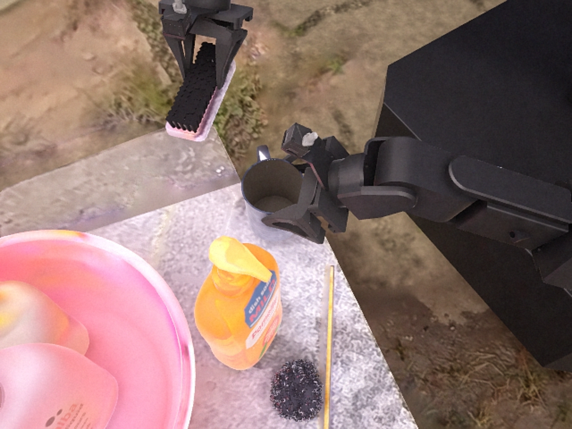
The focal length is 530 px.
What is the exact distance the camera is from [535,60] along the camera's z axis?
0.950m

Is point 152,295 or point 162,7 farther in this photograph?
point 162,7

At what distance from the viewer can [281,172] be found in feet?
2.324

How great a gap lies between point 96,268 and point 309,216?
0.848 ft

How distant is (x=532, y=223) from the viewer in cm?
57.4

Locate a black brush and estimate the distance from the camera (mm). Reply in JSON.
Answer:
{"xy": [187, 110], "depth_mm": 665}

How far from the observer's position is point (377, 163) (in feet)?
1.927

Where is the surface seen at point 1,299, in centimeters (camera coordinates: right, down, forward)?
(-26.8, 8.0, 50.1)

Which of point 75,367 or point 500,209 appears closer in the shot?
point 75,367

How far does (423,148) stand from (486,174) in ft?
0.236

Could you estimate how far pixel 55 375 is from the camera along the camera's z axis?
1.548ft

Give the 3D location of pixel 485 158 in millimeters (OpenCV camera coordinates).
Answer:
(320, -90, 853)

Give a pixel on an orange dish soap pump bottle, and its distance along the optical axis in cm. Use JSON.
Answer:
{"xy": [248, 316], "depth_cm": 50.7}

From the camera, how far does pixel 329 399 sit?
0.644m

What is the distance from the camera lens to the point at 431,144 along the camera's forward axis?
865 mm

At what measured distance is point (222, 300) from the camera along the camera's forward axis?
0.496 metres

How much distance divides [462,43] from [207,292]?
0.723 metres

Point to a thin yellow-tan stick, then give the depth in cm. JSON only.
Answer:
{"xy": [332, 284], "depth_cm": 71.0}

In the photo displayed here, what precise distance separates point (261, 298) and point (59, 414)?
214mm

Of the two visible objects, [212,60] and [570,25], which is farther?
[570,25]
